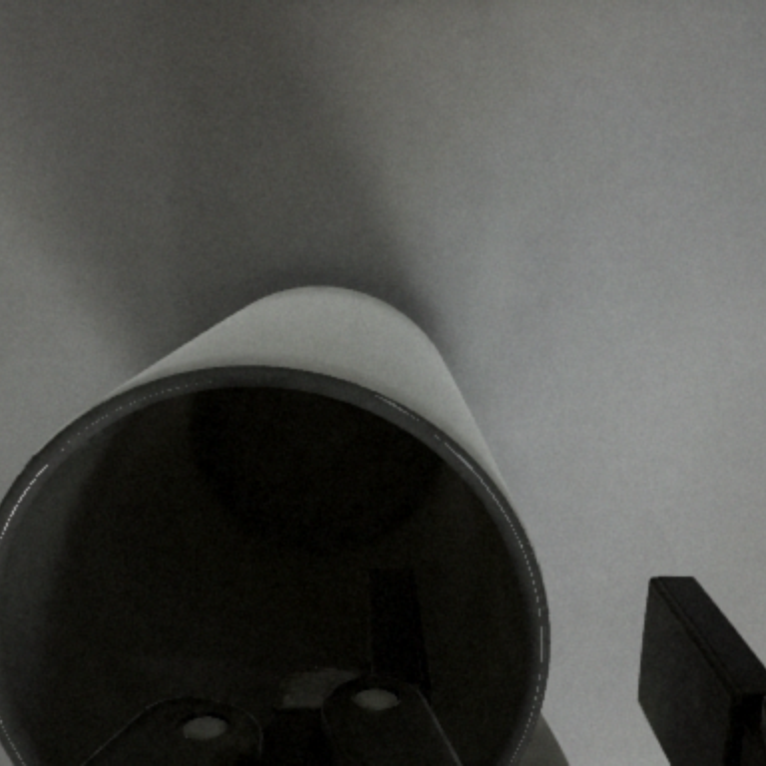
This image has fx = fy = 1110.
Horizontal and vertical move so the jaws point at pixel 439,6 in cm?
left: 0.5 / up: 10.2
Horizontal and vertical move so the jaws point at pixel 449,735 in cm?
left: 1.1 / down: 2.3
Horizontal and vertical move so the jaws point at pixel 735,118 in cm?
right: 6.5 / up: 7.7
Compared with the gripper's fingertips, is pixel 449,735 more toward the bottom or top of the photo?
bottom
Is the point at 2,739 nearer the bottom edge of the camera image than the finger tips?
yes
